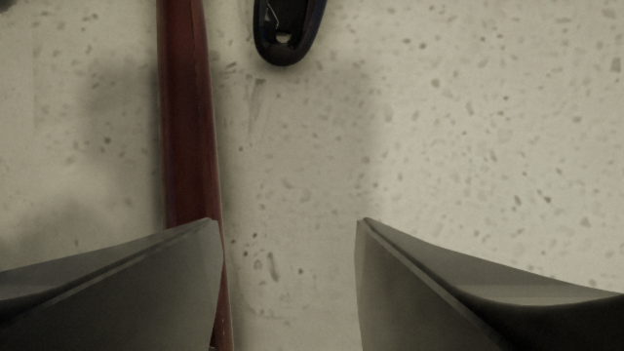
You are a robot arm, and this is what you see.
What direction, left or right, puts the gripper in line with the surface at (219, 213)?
left
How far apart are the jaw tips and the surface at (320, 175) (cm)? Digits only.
8.7
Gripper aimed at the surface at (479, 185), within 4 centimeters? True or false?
false
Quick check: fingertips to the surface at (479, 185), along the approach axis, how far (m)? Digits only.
0.061
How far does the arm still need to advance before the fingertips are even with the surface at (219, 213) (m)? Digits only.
0.059
